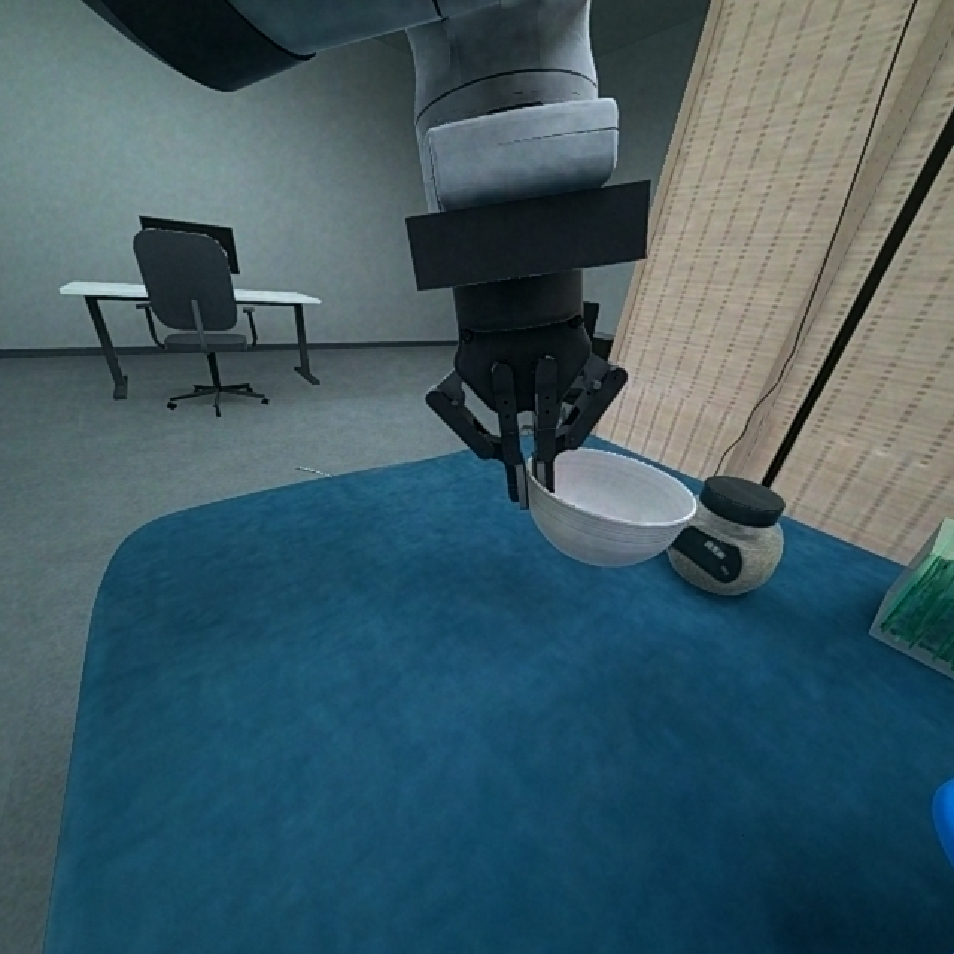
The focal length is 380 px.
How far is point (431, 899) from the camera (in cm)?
17.3
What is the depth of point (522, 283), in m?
0.19
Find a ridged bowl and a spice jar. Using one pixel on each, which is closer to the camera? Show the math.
Ridged bowl: at (622, 528), depth ~ 22.6 cm
Spice jar: at (716, 543), depth ~ 34.3 cm
Comparison: 22.6 < 34.3
Closer to the camera: ridged bowl
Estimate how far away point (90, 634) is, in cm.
28.0
